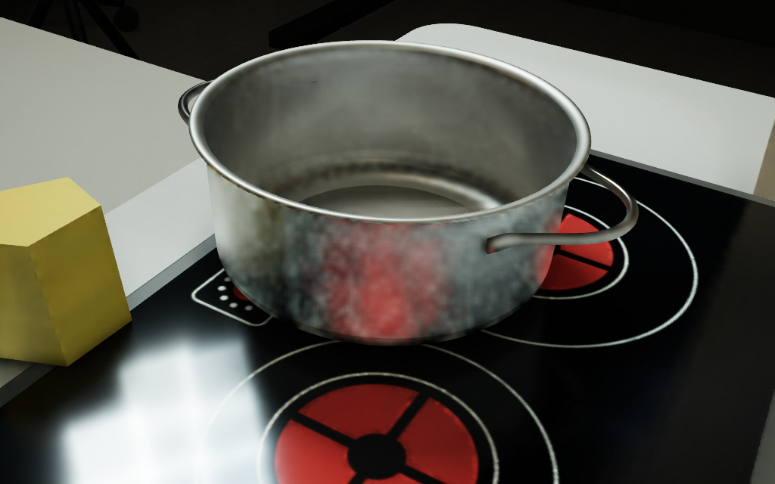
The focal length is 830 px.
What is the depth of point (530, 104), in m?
0.286
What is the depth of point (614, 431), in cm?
22.2
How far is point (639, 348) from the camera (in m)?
0.250
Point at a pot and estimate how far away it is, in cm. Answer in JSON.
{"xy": [440, 212], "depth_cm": 30.5}
